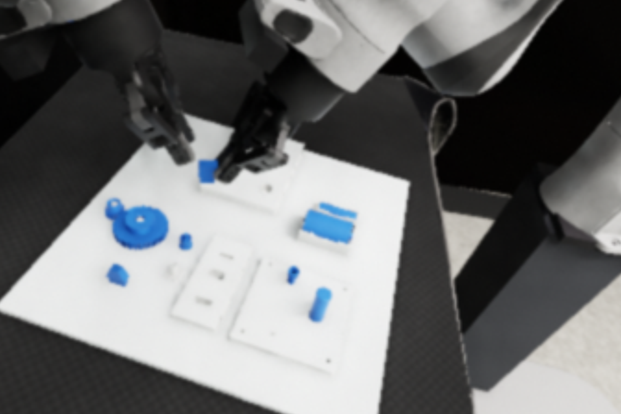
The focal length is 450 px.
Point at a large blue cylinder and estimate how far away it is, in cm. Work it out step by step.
Position in the image: (342, 231)
Edge pixels: (305, 219), (350, 234)
Size in pixels = √((350 - 305)² + (234 - 219)²) = 47 px
Real size ≈ 5.8 cm
Depth = focal length × real size / size in pixels = 450 × 5.8 / 47 = 55.5 cm
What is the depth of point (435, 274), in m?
0.56
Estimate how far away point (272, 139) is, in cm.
43.5
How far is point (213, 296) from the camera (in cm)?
47.4
